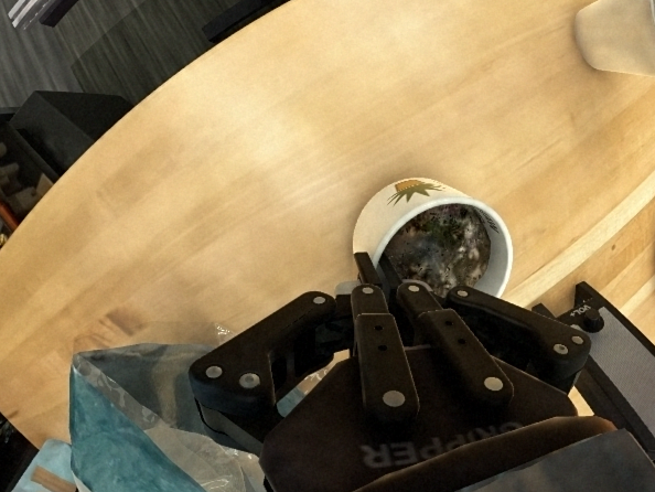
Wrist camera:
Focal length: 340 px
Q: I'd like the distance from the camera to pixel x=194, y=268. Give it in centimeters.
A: 22.1 cm
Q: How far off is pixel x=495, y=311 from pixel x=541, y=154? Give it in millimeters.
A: 171 mm
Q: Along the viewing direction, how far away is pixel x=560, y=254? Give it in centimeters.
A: 24.5 cm
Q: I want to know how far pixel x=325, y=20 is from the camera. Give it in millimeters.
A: 173 mm
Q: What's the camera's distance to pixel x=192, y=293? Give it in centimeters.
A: 22.8 cm
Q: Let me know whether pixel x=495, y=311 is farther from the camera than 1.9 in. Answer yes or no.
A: Yes
